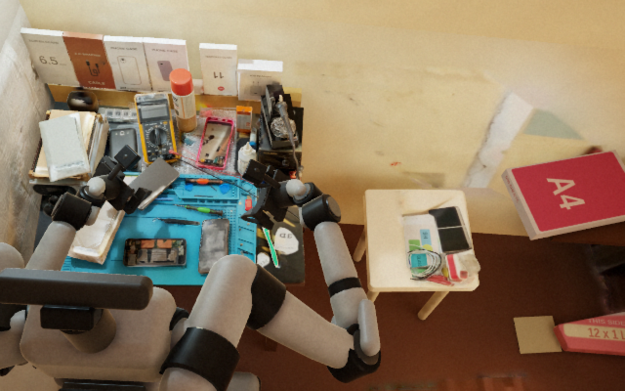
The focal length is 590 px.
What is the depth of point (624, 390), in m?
2.17
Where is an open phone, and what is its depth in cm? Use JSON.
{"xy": [146, 257], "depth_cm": 143.8}
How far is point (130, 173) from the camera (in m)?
1.54
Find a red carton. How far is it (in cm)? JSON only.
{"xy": [602, 337], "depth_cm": 220.2}
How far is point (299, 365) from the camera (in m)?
2.09
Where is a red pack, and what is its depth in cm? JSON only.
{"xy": [576, 201], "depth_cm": 172.8}
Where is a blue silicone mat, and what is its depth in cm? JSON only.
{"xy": [138, 230], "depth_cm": 147.5}
